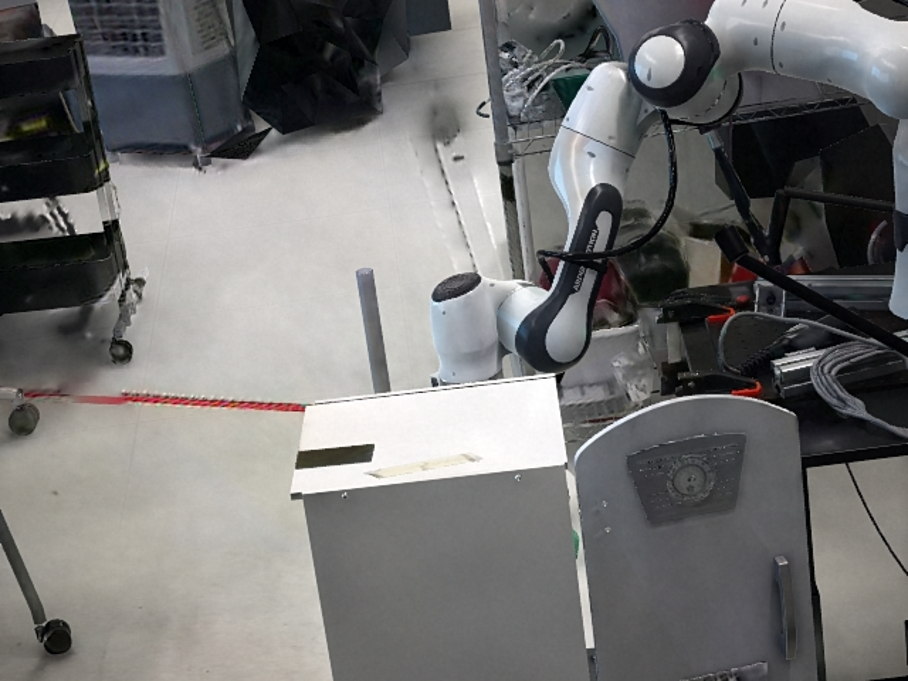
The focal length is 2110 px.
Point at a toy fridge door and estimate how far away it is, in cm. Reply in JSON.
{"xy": [684, 480], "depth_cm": 232.9}
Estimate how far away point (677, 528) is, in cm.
235.3
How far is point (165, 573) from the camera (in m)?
3.98
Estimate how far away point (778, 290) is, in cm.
291.7
